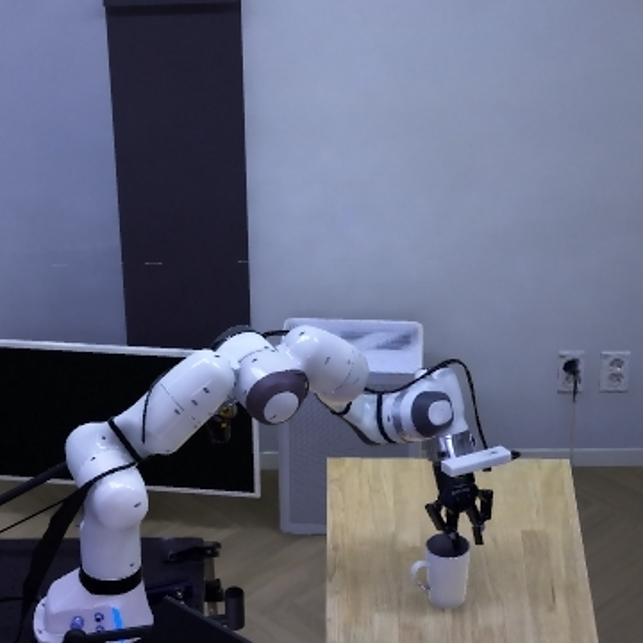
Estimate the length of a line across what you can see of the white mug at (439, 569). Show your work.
Physical size ≈ 11.0 cm
Edge pixels: (410, 566), (467, 573)
Size in pixels = sqrt((467 - 410)^2 + (573 - 566)^2) = 57 px
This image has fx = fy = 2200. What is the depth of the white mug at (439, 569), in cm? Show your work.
Distance = focal length * physical size / size in pixels = 2200 * 11.0 / 57 = 424.6 cm
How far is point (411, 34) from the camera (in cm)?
526.9
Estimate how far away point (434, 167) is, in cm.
544.3
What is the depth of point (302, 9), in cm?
526.1
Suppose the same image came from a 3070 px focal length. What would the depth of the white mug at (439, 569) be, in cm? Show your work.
Distance = focal length * physical size / size in pixels = 3070 * 11.0 / 57 = 592.5 cm
